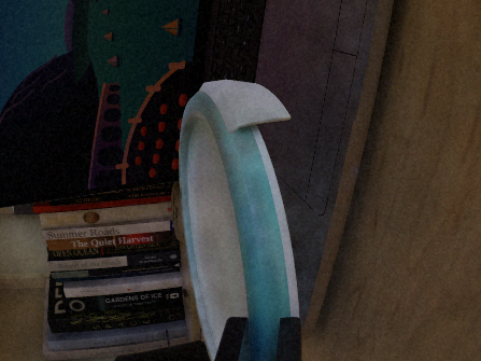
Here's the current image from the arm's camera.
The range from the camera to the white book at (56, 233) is 40.0cm.
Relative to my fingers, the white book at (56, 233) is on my left.
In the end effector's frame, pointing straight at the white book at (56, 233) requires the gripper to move down.
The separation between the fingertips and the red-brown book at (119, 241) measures 43.8cm.
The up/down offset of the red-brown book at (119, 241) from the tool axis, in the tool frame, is 10.0cm down.
